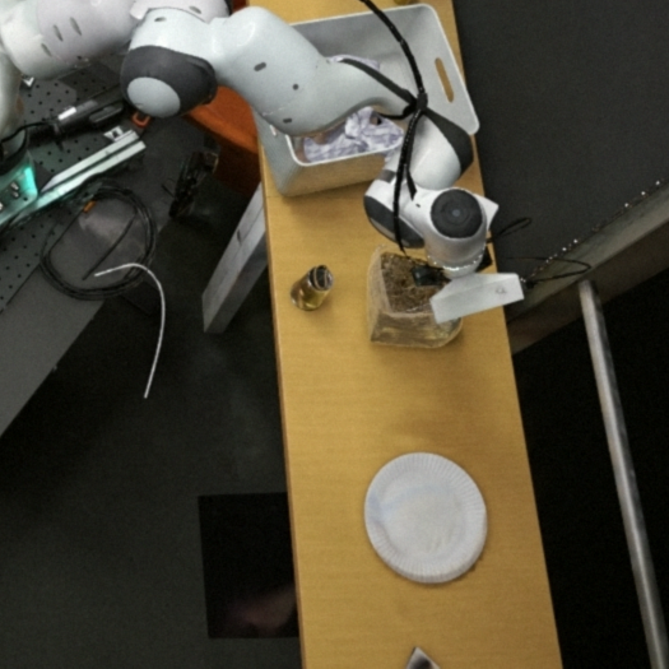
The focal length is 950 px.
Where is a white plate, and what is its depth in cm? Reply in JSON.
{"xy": [421, 533], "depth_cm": 167.8}
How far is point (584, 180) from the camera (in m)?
1.636
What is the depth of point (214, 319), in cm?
240.0
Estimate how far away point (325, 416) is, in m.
1.718
